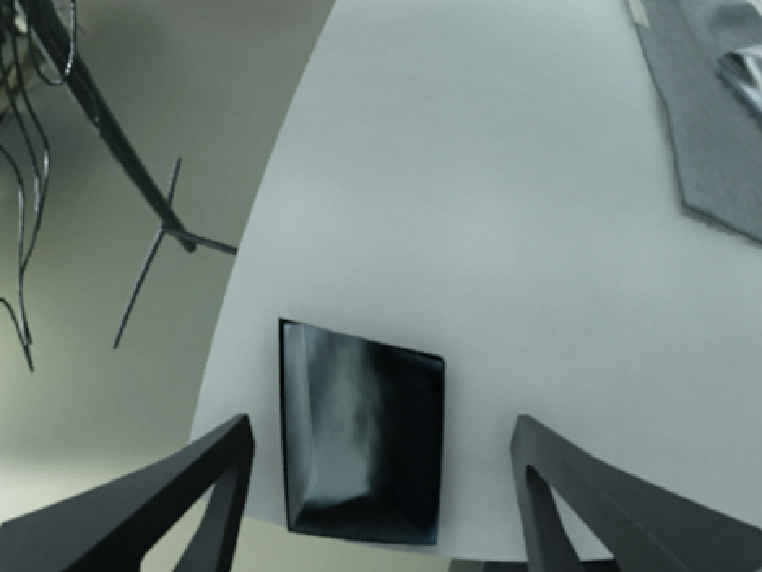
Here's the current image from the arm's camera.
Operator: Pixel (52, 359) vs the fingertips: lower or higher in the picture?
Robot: higher
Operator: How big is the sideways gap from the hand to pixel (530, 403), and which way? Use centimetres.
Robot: right 5.1cm
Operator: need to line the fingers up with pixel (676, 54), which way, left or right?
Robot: right
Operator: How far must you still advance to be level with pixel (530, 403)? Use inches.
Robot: 0.7in
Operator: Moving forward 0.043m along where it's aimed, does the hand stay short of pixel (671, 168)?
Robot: yes
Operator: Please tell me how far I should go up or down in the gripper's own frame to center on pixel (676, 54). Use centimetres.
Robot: up 15.0cm
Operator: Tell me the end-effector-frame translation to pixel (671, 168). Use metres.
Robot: right 0.145m, up 0.074m and forward 0.085m
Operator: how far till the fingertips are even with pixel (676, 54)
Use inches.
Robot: 5.6in
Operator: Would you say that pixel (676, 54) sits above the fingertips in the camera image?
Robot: yes
